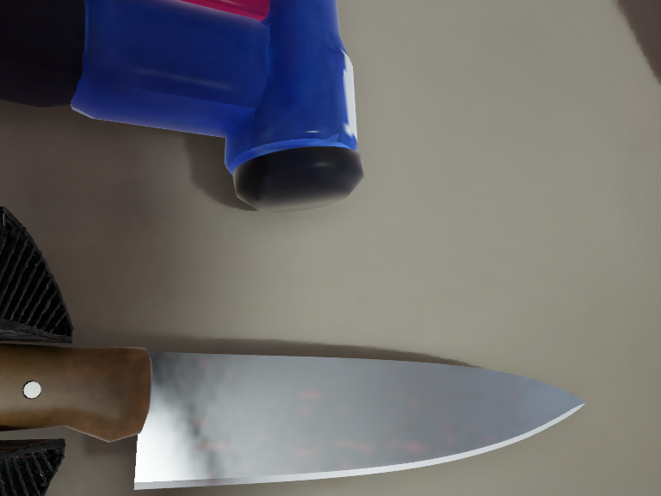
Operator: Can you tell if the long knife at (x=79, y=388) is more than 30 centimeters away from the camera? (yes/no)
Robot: No.
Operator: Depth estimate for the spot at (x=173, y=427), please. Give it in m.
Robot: I'd say 0.201 meters.
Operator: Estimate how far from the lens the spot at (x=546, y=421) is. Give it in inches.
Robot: Roughly 11.1 inches.
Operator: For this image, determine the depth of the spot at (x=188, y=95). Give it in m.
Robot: About 0.216 meters.
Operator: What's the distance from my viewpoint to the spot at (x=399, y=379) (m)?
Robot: I'd estimate 0.246 meters.
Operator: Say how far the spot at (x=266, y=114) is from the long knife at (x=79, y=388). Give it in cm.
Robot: They're about 10.2 centimeters apart.
